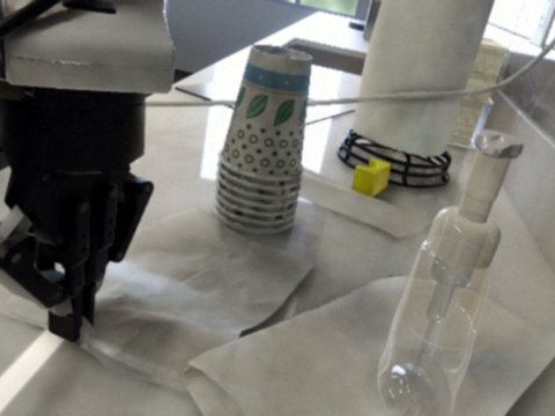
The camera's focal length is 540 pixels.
(1) Can you tell how much farther the camera is from the black paper towel holder near (348, 149) than from the clear soap dispenser bottle near (419, 335)?
Solution: approx. 45.4 centimeters
(2) Are the camera and pixel (552, 306) separated by more than 31 centimeters? Yes or no?
Solution: yes
(3) Which is the more distant of the flat white paper near (318, 184) and pixel (348, 94)?
Solution: pixel (348, 94)
(4) Relative to the camera, is pixel (261, 94) farther off than pixel (244, 365)? Yes or no?
Solution: yes
(5) please estimate depth for pixel (360, 257)
Solution: approx. 53.5 centimeters
(6) From where the camera is, is pixel (93, 291) the more distant one compared to pixel (220, 185)? Yes or no?
Solution: no
(7) What's the distance between the clear soap dispenser bottle near (419, 335) and the flat white paper near (318, 184)?
Solution: approx. 36.6 centimeters
